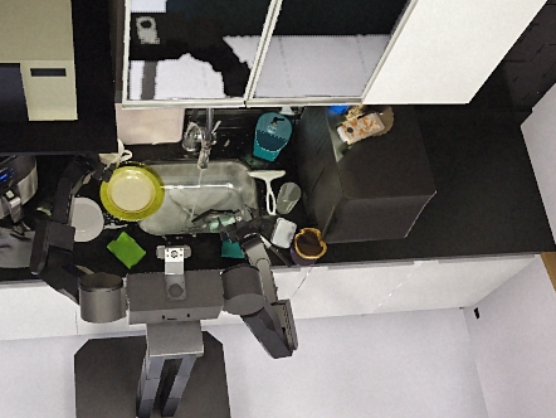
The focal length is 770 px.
I'd like to know the distance between the drinking glass near (287, 195) and the spot at (68, 19). Answer in meters.
Answer: 1.19 m.
is the drinking glass near (287, 195) further away than 5 m from cam
Reply YES or NO.
Answer: NO.
distance camera the large black appliance near (390, 174)
Answer in meters.
Answer: 2.49 m.
Taking depth into account, what's the distance between the spot at (198, 291) and the large black appliance near (390, 174)? Answer in meters.
Answer: 0.77 m.
What's the distance between the spot at (542, 321) and the spot at (442, 132)? Answer in meters.
Answer: 0.87 m.
